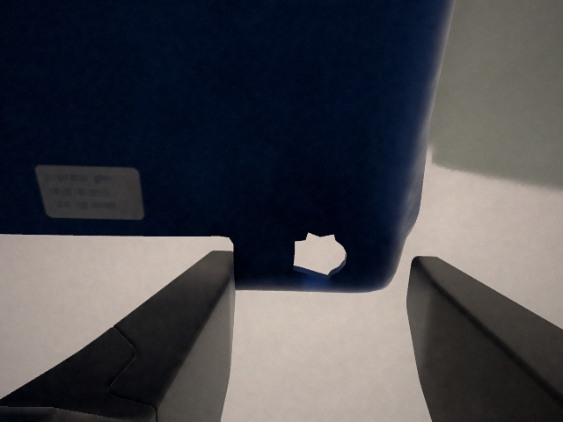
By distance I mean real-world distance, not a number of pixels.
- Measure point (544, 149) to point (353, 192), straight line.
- About 71 millimetres
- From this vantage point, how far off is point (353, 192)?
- About 95 millimetres
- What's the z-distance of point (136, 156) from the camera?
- About 91 millimetres
